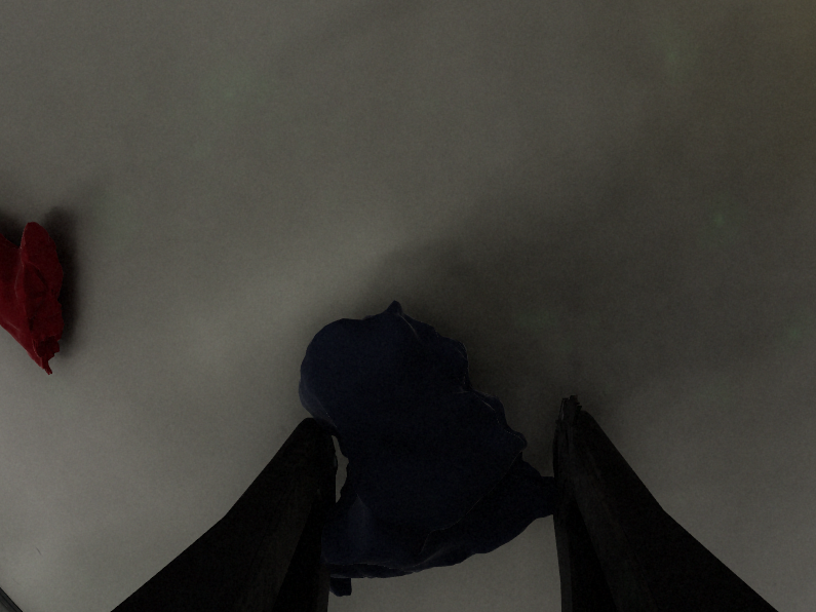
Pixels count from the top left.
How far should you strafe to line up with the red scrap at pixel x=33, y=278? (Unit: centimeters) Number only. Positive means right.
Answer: -10.0
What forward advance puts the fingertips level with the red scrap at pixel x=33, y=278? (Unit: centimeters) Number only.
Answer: 1.4
